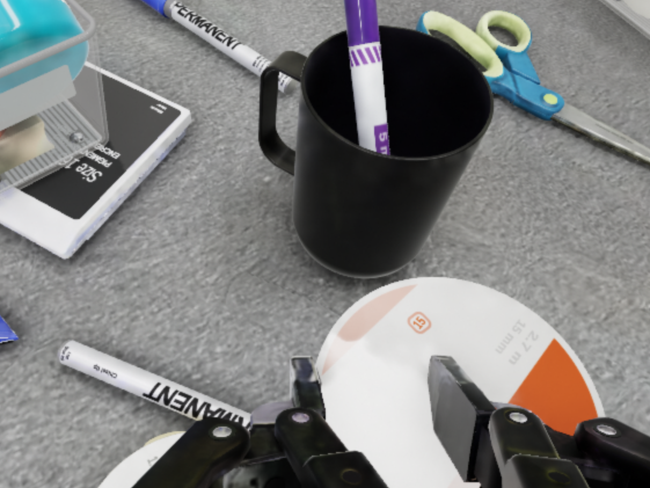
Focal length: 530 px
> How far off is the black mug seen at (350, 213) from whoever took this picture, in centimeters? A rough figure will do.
25 cm
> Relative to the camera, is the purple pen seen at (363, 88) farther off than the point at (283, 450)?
yes
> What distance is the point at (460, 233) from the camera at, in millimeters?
331 mm
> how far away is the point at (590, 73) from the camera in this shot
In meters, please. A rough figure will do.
0.43 m
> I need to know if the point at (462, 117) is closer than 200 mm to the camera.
no
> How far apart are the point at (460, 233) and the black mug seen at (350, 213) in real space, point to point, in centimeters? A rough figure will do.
11 cm
